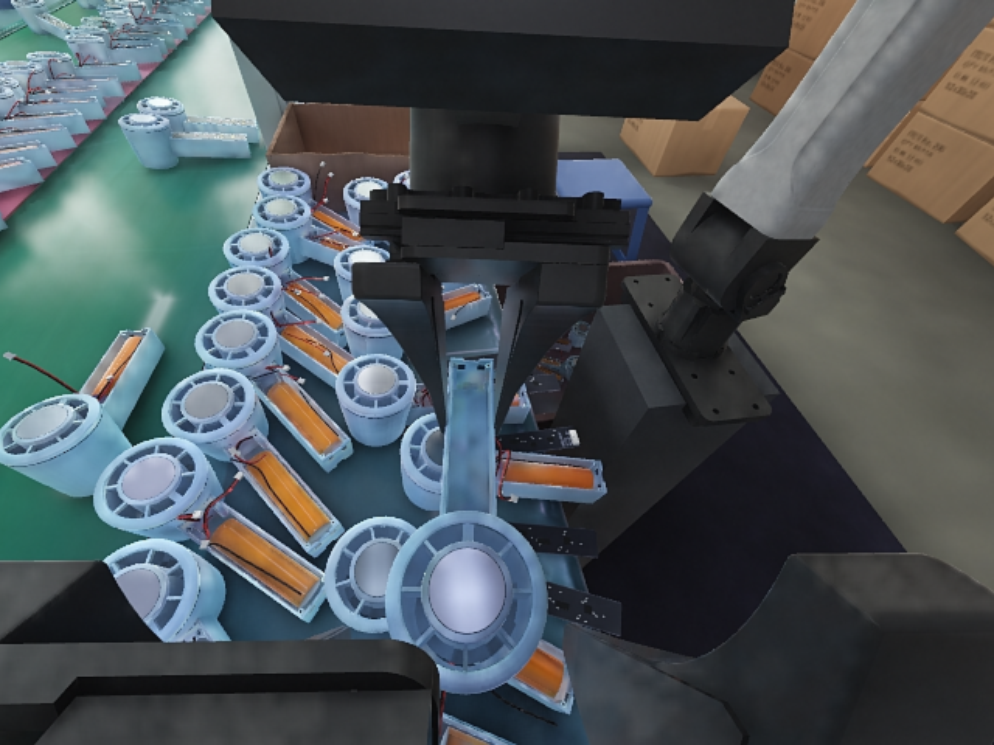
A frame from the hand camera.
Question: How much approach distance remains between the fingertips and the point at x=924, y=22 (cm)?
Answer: 12.8 centimeters

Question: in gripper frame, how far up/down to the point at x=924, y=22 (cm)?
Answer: up: 23.9 centimeters

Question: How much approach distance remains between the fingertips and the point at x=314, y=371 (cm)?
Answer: 24.7 centimeters

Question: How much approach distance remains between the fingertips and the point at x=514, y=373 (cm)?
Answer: 5.7 centimeters

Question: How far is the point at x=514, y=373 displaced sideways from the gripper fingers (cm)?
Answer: right: 2.5 centimeters

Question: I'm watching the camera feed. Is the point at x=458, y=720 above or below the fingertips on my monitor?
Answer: below

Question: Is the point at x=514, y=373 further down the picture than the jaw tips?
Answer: no

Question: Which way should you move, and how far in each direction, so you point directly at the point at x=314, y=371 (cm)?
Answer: left: 13.3 centimeters, up: 2.4 centimeters

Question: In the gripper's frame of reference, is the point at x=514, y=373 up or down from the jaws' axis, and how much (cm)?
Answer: up: 7.9 centimeters

